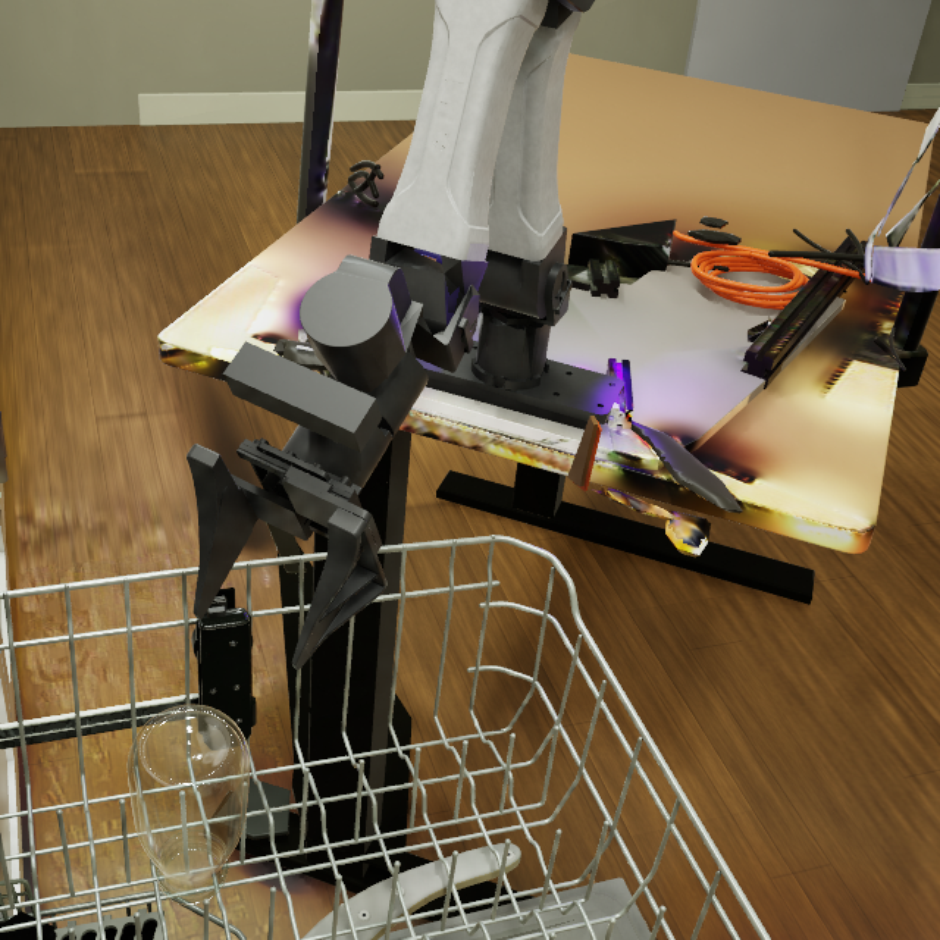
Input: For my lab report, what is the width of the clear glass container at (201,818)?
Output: To fit around the clear glass container at (201,818), the fingers should spread 7.3 cm.
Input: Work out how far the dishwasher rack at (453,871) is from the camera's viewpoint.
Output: The distance from the camera to the dishwasher rack at (453,871) is 86.2 cm.
